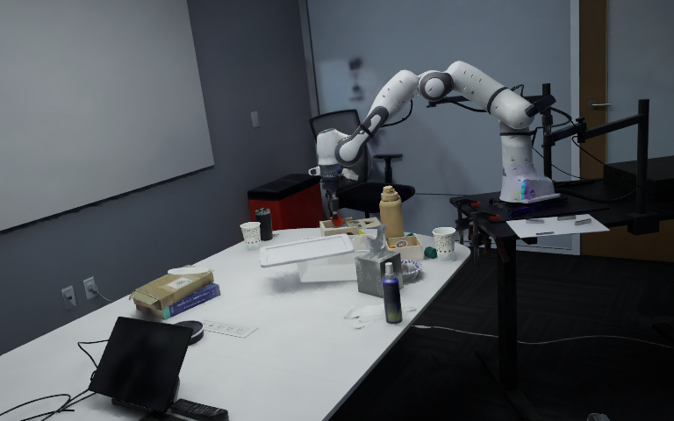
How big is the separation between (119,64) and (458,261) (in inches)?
84.88

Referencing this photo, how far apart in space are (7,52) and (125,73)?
65.1 centimetres

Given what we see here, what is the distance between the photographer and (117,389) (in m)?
1.53

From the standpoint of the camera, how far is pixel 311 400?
149.5 centimetres

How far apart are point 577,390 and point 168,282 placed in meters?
1.77

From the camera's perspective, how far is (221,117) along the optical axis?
13.215 feet

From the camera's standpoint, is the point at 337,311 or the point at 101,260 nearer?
the point at 337,311

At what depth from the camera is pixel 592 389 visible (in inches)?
102.57

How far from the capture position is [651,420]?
236.8 centimetres

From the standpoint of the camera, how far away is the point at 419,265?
2.21m

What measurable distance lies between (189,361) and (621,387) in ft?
6.16

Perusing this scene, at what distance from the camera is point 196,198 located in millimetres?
3868

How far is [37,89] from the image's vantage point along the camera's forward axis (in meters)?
2.91

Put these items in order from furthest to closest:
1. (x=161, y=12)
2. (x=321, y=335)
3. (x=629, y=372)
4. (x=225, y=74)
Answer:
1. (x=225, y=74)
2. (x=161, y=12)
3. (x=629, y=372)
4. (x=321, y=335)

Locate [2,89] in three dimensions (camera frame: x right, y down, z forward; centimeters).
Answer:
(-152.3, -54.9, 276.7)

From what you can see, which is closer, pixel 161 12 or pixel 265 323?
pixel 265 323

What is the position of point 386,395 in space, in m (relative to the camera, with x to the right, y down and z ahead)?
(0.223, 0.829, 2.731)
